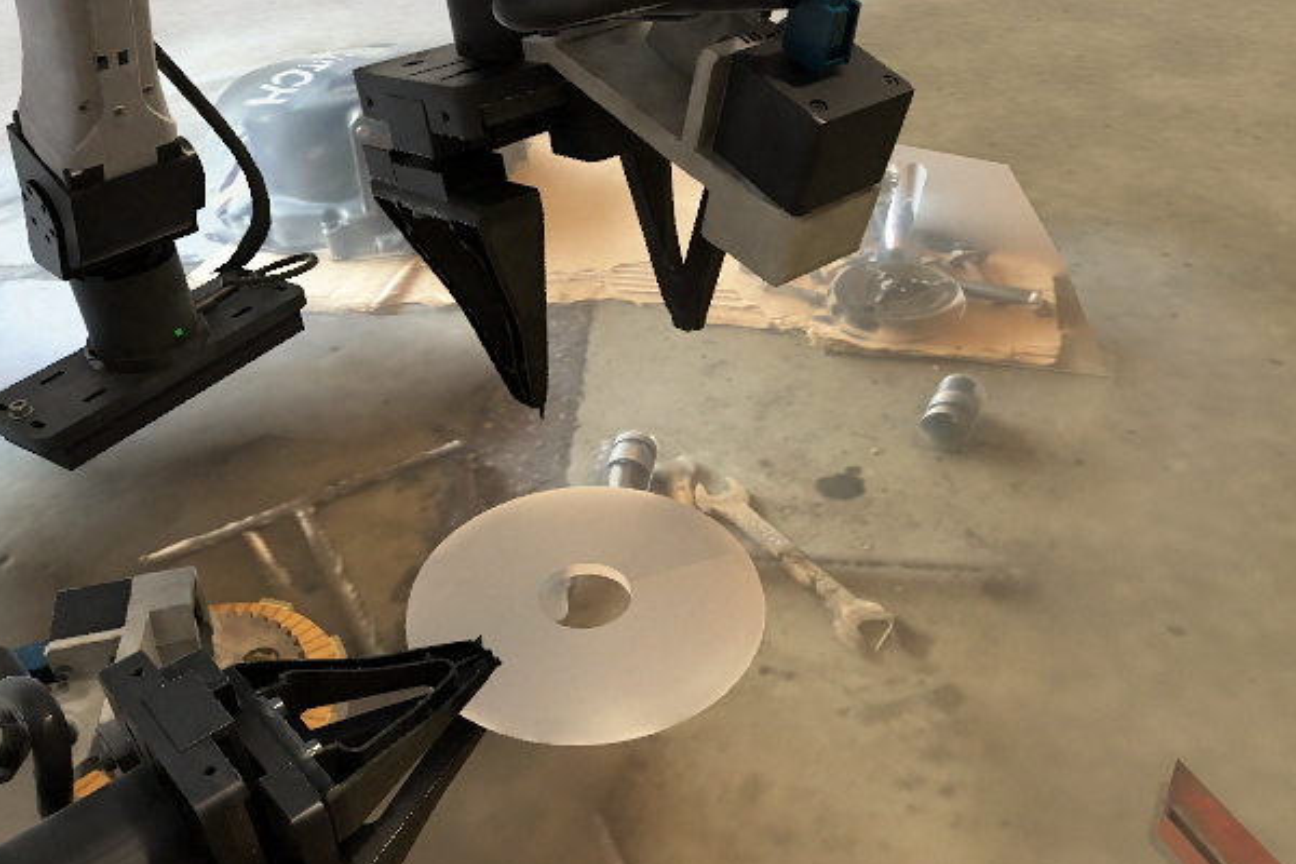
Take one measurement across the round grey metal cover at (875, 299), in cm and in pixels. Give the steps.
Physical size ≈ 8.5 cm
Edges: (827, 299), (965, 299)
Apparent size = 965 - 827 = 138 px
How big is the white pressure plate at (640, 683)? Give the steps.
Physical size ≈ 11.9 cm
Edges: (406, 615), (764, 615)
Apparent size = 764 - 406 = 358 px
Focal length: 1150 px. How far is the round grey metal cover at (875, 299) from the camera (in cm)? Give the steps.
Depth = focal length × physical size / apparent size = 1150 × 8.5 / 138 = 70.8 cm
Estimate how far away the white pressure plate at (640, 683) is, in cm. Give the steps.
Depth = focal length × physical size / apparent size = 1150 × 11.9 / 358 = 38.2 cm
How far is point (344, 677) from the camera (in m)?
0.35
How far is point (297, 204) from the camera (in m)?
0.83
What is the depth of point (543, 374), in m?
0.34
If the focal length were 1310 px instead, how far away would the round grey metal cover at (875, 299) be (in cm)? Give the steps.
Depth = focal length × physical size / apparent size = 1310 × 8.5 / 138 = 80.7 cm
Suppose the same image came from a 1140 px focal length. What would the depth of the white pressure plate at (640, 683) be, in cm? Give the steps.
Depth = focal length × physical size / apparent size = 1140 × 11.9 / 358 = 37.9 cm
